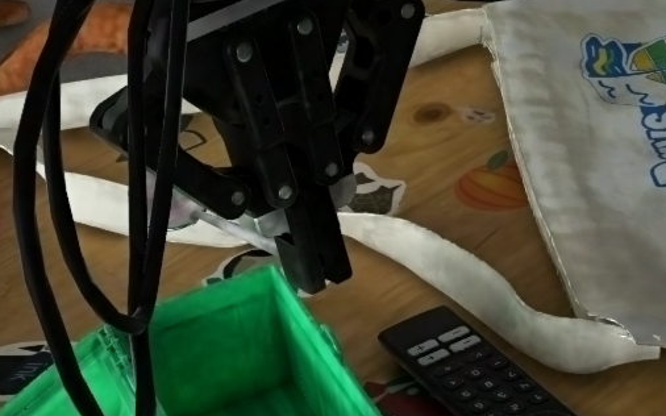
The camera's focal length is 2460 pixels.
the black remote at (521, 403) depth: 102 centimetres
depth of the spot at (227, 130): 89 centimetres
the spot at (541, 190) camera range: 117 centimetres
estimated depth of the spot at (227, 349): 107 centimetres
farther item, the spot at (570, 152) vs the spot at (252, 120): The spot at (570, 152)
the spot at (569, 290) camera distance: 110 centimetres
